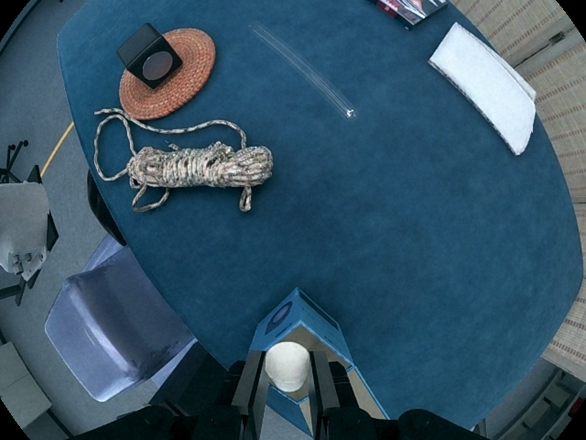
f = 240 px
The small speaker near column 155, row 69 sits 21 cm from the camera.
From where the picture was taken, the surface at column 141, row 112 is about 25 cm away.
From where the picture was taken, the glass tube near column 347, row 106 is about 24 cm away.
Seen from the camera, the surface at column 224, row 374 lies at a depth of 43 cm.
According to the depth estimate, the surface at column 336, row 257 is 26 cm from the camera.
